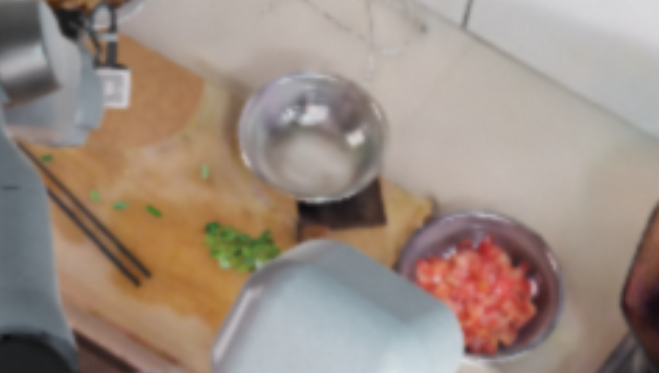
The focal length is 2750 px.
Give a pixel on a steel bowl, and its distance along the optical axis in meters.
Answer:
[287, 115], 3.056 meters

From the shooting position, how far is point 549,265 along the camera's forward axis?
2987 mm

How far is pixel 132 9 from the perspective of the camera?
10.064ft

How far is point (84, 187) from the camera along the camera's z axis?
9.832 feet

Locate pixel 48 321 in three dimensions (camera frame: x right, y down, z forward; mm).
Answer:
(-231, 111, 2257)

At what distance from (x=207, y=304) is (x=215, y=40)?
36.2 cm

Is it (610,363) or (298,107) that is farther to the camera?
(298,107)

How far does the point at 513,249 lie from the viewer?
301.8 centimetres

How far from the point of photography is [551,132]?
3.131 metres

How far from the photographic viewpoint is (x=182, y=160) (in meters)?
3.027

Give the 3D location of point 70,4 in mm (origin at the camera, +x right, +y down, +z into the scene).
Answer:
(-289, -204, 3061)

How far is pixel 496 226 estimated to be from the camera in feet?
9.877

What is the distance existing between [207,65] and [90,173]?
21.5 centimetres

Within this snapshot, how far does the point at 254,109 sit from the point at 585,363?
45.2 cm

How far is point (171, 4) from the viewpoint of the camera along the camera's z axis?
10.397 feet

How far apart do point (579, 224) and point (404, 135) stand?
22.1 cm
